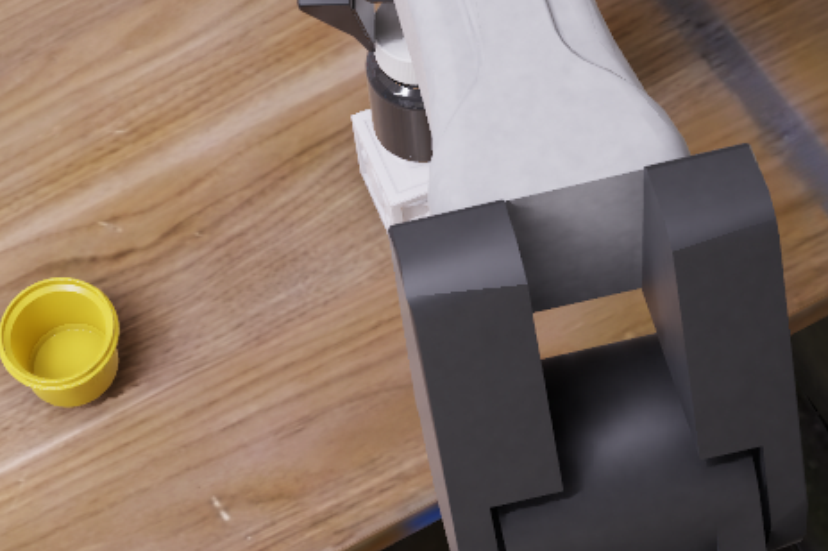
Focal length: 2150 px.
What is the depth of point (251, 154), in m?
1.05
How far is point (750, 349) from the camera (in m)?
0.53
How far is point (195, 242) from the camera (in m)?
1.03
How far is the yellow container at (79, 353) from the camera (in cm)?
99.1
